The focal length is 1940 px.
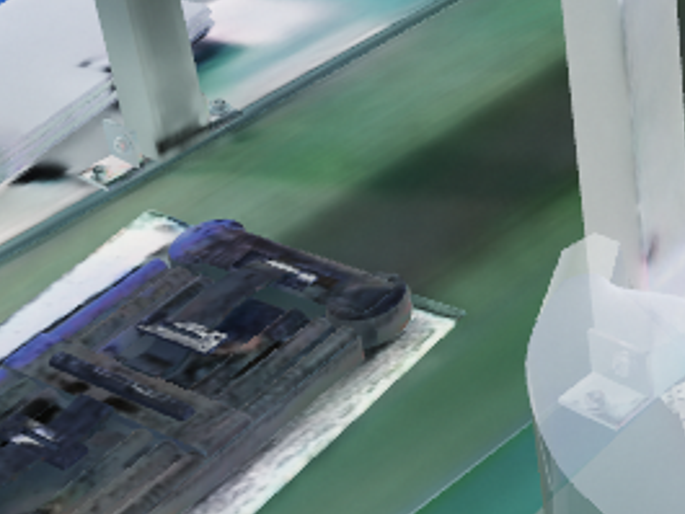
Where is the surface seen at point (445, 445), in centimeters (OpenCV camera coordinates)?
(5.7, 10.3, 106.0)

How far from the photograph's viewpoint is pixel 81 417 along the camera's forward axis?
1.09 metres

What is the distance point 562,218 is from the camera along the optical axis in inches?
48.55

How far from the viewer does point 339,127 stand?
137.7 cm

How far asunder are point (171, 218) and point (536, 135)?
25.6cm

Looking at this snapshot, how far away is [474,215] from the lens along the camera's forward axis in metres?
1.25

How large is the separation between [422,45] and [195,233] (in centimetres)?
31.1

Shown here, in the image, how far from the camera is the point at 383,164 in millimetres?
1325

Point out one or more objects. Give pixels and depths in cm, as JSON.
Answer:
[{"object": "dark rectangular assembly", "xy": [192, 352], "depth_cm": 113.5}, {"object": "post", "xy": [634, 197], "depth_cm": 99.7}]

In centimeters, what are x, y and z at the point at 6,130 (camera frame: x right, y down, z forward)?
(-24.0, -9.1, 139.5)

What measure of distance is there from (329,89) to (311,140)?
75mm

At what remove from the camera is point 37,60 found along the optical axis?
58.45 inches

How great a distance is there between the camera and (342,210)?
1.28m

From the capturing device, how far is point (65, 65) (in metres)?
1.47
